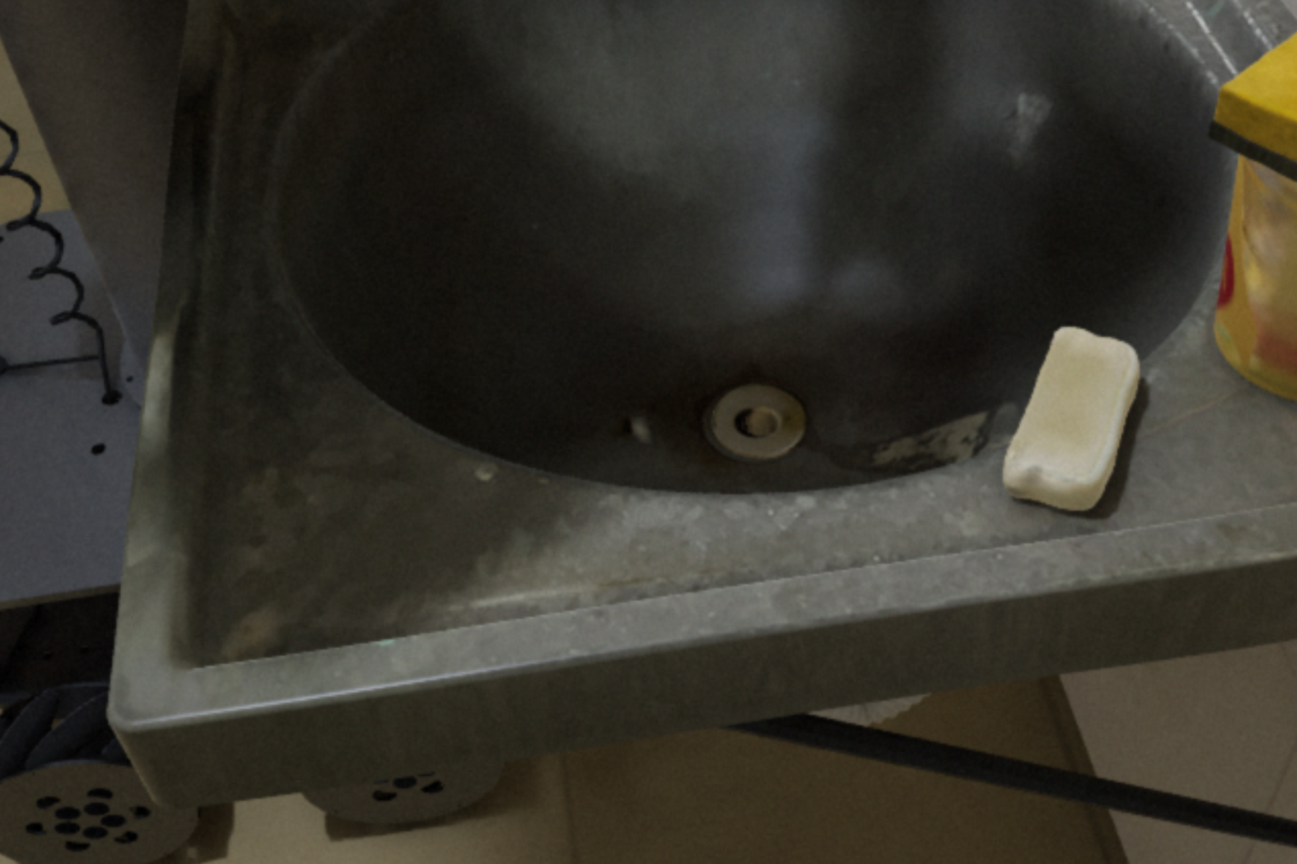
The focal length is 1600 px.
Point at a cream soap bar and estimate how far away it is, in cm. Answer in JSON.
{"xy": [1089, 382], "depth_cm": 64.2}
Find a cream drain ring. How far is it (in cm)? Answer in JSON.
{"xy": [764, 413], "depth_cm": 96.0}
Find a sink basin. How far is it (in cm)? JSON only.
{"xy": [666, 58], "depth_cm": 102.1}
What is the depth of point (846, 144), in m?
1.01
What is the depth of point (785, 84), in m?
1.02
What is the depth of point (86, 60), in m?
1.12
